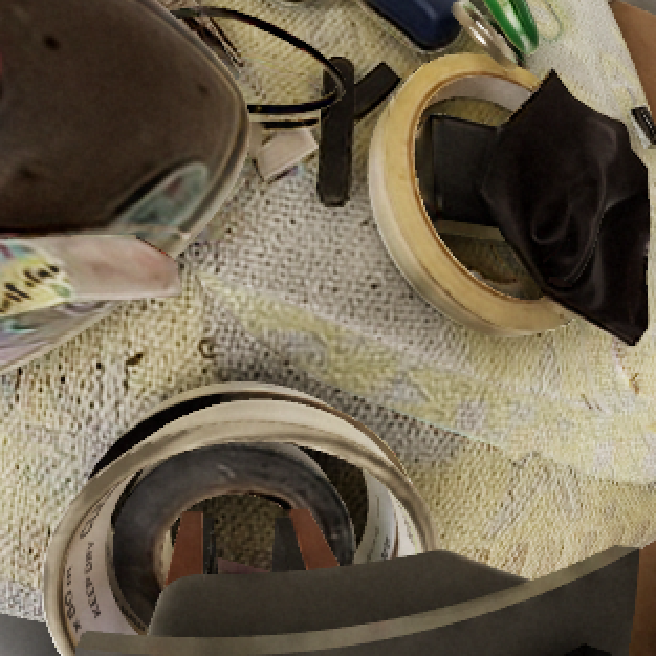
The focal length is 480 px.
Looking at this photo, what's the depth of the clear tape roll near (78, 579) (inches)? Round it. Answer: 4 in
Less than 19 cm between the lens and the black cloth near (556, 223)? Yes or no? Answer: yes
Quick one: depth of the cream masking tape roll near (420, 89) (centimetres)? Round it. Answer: 15 cm
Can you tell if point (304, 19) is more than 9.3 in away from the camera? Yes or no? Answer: no
